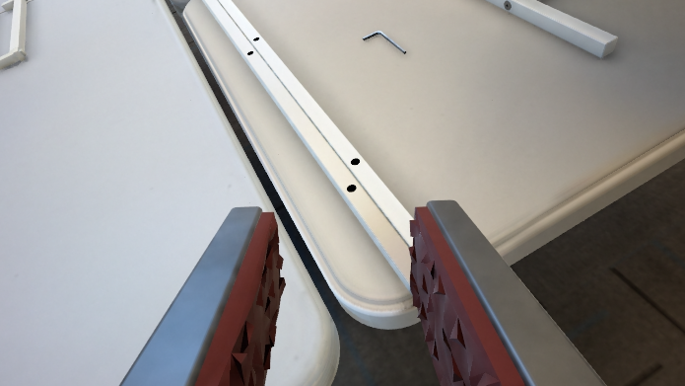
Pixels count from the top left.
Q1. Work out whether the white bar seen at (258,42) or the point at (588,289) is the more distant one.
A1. point at (588,289)

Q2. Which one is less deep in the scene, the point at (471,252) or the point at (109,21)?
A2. point at (471,252)

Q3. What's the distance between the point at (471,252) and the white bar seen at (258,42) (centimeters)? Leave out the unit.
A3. 48.3

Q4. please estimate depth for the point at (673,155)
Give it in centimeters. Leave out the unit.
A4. 32.0

